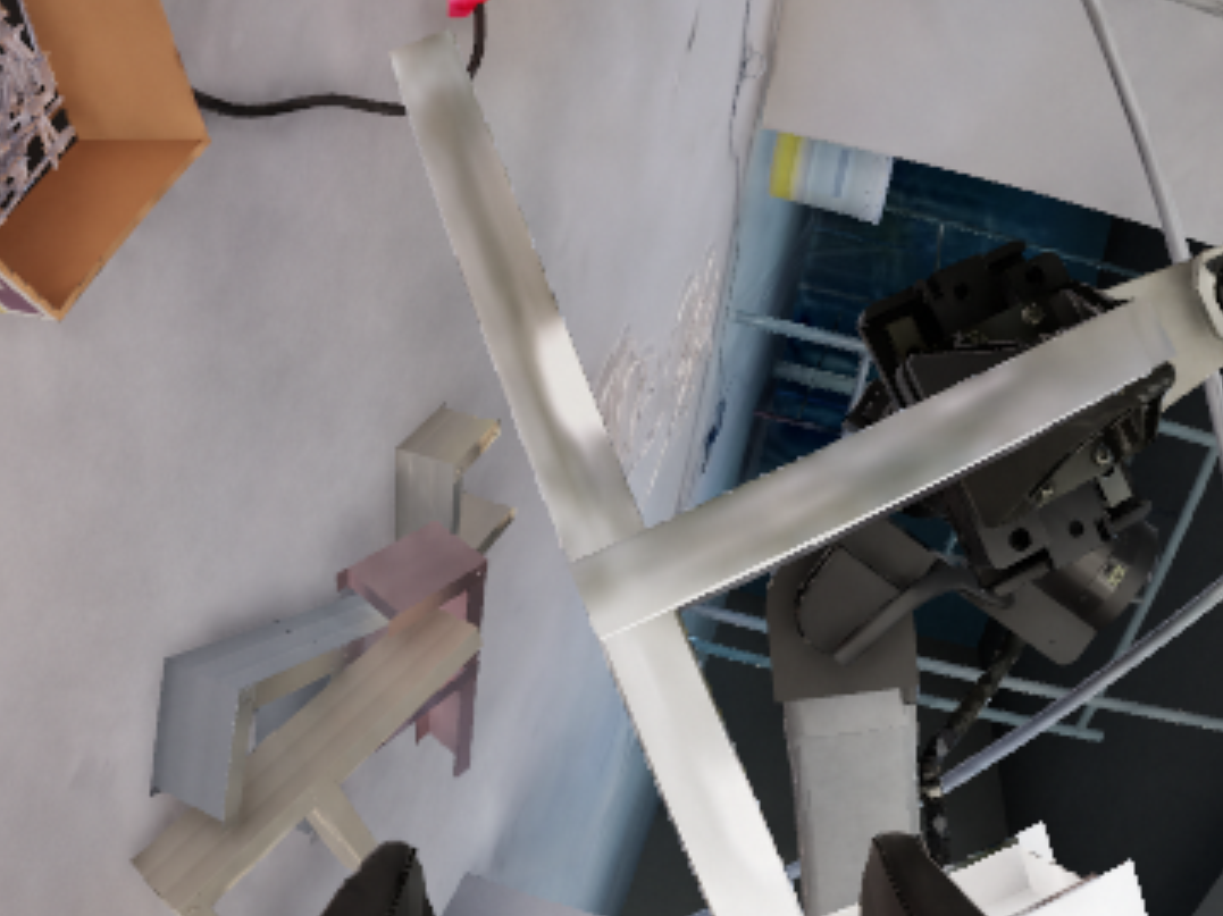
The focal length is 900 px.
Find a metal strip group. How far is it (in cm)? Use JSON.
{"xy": [441, 577], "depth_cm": 52.8}
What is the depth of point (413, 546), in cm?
54.4
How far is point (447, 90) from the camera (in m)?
0.193
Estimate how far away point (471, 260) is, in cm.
18.3
